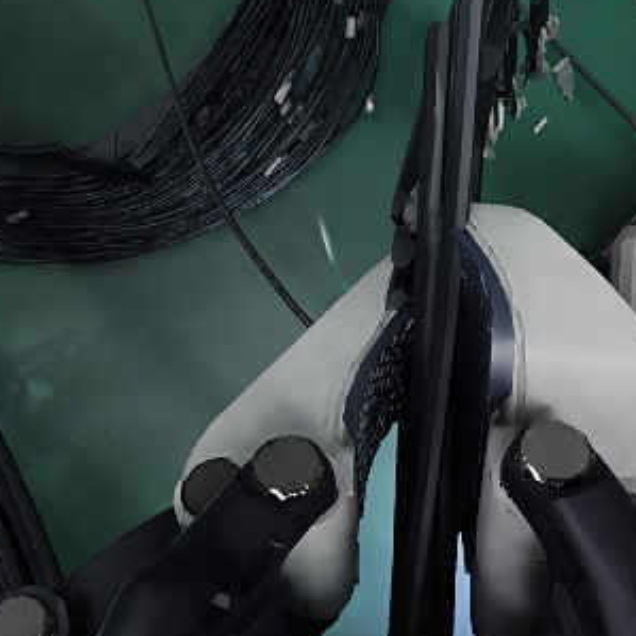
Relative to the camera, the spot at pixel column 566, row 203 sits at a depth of 533 mm.
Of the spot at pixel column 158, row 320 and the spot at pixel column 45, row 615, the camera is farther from the spot at pixel column 158, row 320.
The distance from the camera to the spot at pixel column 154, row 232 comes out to 565 mm.
